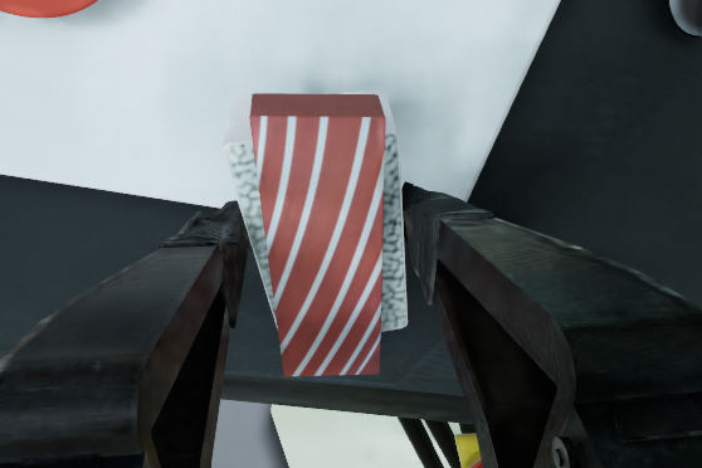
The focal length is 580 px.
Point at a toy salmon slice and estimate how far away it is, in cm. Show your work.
Pixel: (342, 213)
Edge pixels: (265, 234), (383, 234)
Apparent size = 383 − 265 = 118 px
True size ≈ 2.5 cm
Depth = focal length × true size ÷ apparent size = 580 × 2.5 ÷ 118 = 12.3 cm
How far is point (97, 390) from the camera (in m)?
0.068
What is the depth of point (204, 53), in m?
0.166
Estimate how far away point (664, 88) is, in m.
0.191
